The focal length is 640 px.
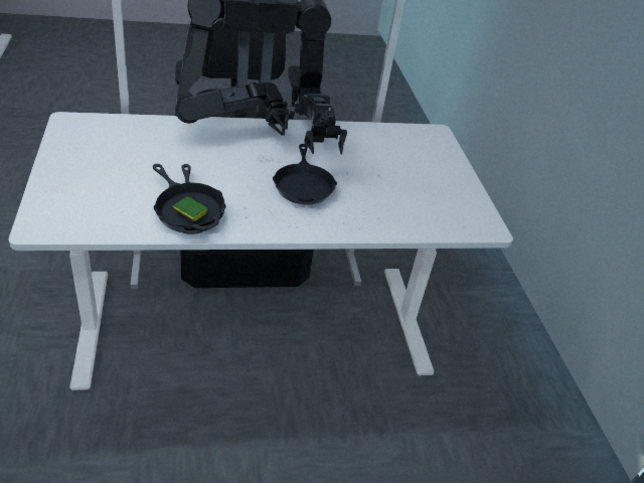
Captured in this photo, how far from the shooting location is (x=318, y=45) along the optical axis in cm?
243.9

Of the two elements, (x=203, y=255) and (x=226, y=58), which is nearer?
(x=203, y=255)

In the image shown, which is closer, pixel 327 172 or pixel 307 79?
pixel 327 172

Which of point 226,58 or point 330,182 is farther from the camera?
point 226,58

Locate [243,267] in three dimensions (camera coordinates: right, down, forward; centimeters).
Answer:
(-35.8, 11.6, 291.8)

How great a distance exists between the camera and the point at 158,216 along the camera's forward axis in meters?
2.036

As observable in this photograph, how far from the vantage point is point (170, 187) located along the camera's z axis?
2144 millimetres

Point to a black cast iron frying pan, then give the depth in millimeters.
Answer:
(309,179), 2359 millimeters

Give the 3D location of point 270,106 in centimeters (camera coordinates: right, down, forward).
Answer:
(-19.4, -50.8, 241.2)

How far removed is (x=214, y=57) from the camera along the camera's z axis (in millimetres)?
3457

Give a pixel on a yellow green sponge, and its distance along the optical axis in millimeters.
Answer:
[190, 210], 2074 millimeters

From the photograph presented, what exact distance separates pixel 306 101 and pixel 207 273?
0.919 m

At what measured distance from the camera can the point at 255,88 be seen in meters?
2.434

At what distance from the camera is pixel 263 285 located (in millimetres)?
3011

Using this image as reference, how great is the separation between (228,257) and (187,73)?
86.5cm

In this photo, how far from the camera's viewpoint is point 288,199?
224.1cm

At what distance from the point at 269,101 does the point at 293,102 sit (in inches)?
41.89

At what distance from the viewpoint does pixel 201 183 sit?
217.3 cm

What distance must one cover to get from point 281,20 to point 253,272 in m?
1.133
